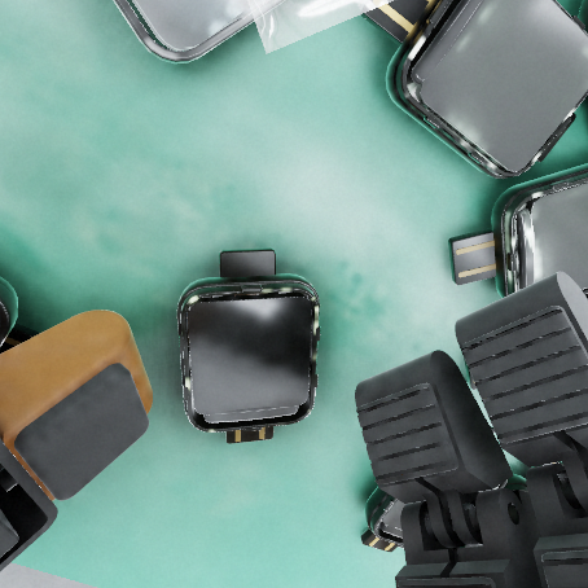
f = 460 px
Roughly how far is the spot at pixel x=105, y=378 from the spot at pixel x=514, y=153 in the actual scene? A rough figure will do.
10cm
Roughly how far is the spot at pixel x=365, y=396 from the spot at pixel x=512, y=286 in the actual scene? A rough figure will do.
5cm
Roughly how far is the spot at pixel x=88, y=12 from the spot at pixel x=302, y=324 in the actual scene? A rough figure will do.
8cm
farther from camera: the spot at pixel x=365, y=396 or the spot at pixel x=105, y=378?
the spot at pixel x=365, y=396
